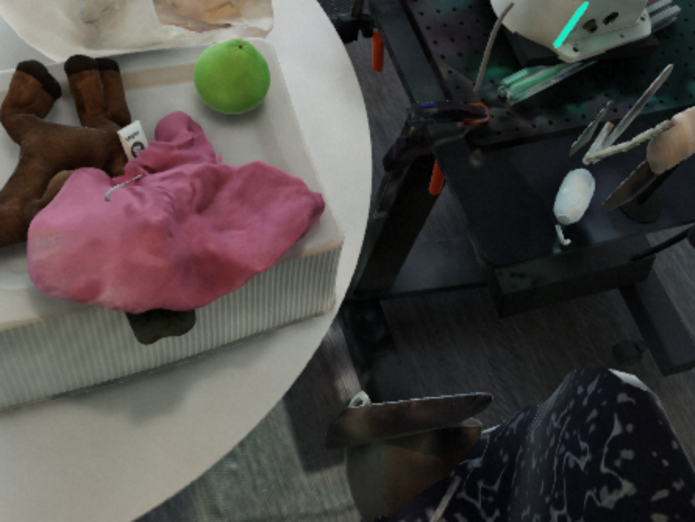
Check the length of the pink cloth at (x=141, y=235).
~216 mm
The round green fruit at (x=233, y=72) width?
~77 mm
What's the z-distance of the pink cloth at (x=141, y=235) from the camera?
~693 mm
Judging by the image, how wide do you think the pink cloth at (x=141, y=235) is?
~151 mm
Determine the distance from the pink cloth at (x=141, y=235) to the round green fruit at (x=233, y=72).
~205 mm
